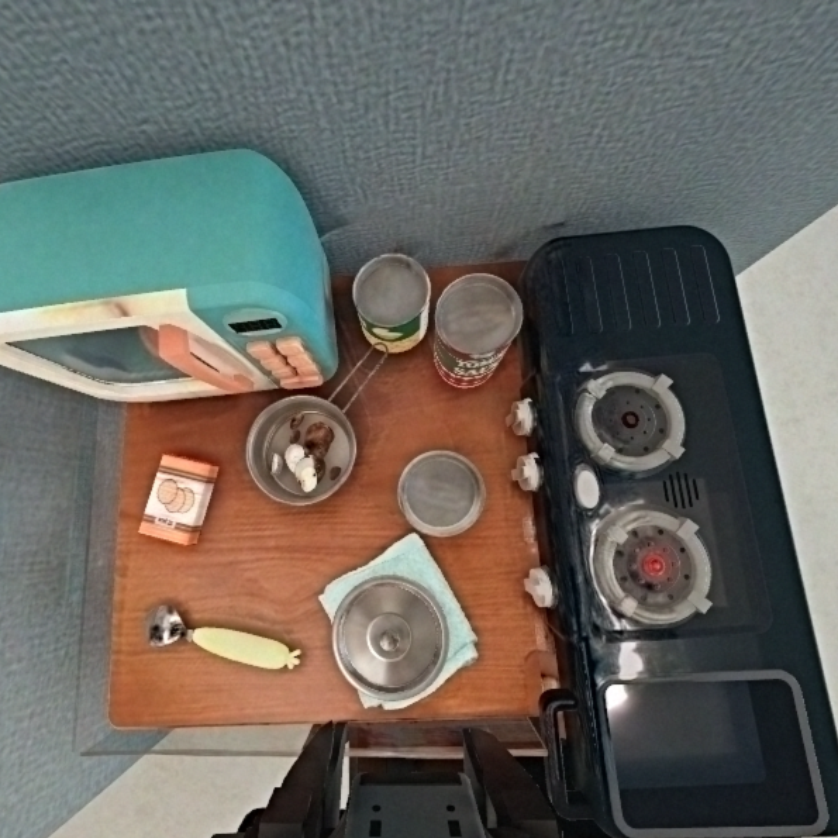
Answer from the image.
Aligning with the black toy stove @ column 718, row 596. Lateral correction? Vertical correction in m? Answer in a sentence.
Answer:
In the wrist camera view, aligning the jaws with the black toy stove @ column 718, row 596 takes a move of 0.238 meters right and 0.035 meters up.
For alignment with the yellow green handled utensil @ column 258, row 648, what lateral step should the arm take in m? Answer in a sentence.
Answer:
Taken left-right from the claw, the yellow green handled utensil is located 0.116 meters left.
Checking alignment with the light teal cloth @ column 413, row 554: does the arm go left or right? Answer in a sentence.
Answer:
Relative to the end effector, the light teal cloth falls on the right.
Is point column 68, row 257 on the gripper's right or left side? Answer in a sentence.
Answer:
In this image, point column 68, row 257 sits on the gripper's left.
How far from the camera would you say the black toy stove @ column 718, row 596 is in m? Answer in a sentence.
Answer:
The black toy stove @ column 718, row 596 appears at a camera distance of 0.273 meters.
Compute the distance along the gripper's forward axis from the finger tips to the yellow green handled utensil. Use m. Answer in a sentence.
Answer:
Looking down the gripper's axis, the fingertips are behind the yellow green handled utensil by 0.160 meters.
